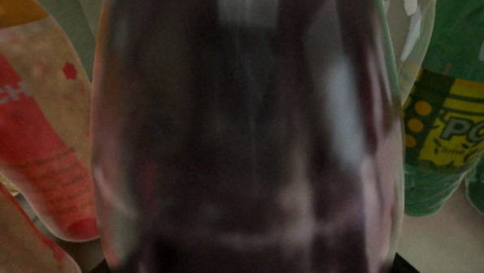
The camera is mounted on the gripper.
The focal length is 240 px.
Estimate how far the spot at pixel (x=81, y=225) sits to the left or right of the gripper tips.
A) 12.3 cm right
B) 12.3 cm left
B
How should the TCP move vertically in its camera image, up or down, to point straight at the spot at pixel (x=59, y=99)?
A) up
B) down
A
Relative to my gripper, is the spot at pixel (x=32, y=41) on the left or the right?
A) right
B) left
B
What lateral correction lines the TCP up with the spot at pixel (x=59, y=99)?
A) 10.6 cm left
B) 10.6 cm right
A
Does the hand have to go higher or lower in its camera image to point at the spot at pixel (x=32, y=41)?
A) up
B) down
A
distance from camera to the spot at pixel (x=32, y=41)?
A) 7.7 cm
B) 11.7 cm
C) 27.0 cm
D) 17.8 cm
B
